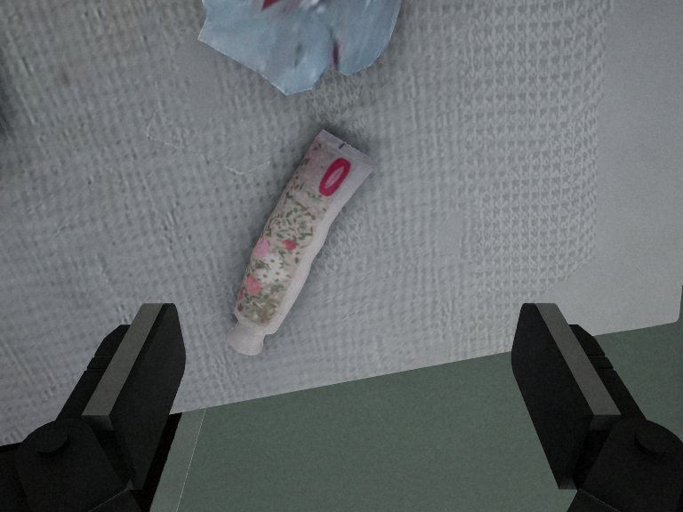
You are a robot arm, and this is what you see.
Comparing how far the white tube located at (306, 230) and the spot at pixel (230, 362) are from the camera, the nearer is the white tube located at (306, 230).
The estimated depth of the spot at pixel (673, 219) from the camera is 40.1 cm.
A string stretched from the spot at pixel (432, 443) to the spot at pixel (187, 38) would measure 135.1 cm.
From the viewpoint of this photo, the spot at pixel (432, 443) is 145.5 cm away.
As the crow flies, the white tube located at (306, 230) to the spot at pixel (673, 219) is 28.2 cm.
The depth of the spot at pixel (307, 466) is 148.7 cm.
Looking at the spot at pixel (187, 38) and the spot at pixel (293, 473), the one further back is the spot at pixel (293, 473).
